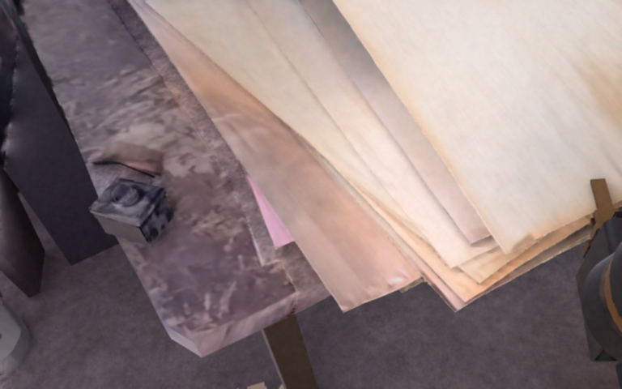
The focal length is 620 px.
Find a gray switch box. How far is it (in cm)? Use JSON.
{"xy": [151, 209], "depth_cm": 87.7}
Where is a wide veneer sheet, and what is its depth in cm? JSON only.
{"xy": [411, 187], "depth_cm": 79.1}
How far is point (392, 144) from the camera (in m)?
0.852
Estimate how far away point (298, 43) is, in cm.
105.7
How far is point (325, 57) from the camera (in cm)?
101.6
